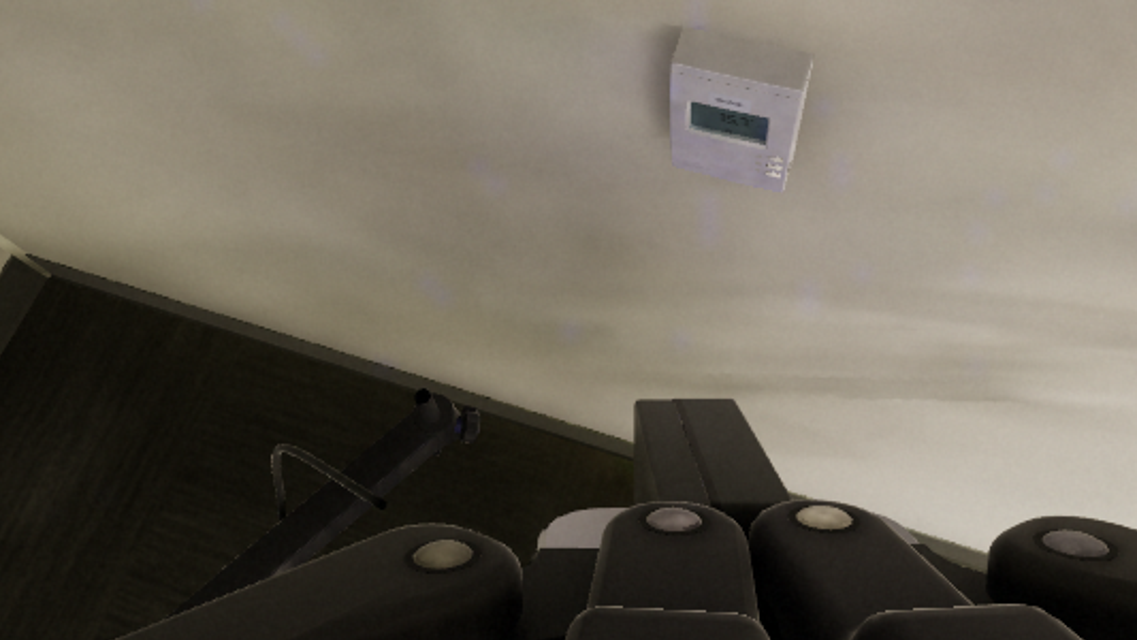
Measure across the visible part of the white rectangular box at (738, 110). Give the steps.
Actual size ≈ 7.5 cm
Edges: (670, 96), (799, 123)
Size in the image = √((799 − 670)² + (123 − 96)²) = 132 px
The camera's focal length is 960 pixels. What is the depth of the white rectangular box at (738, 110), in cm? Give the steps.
Depth = focal length × actual size ÷ size in the image = 960 × 7.5 ÷ 132 = 54.5 cm
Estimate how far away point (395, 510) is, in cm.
155.8
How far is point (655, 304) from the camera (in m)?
0.929
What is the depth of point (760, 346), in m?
0.937
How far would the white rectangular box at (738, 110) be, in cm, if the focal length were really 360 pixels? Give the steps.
Depth = focal length × actual size ÷ size in the image = 360 × 7.5 ÷ 132 = 20.5 cm
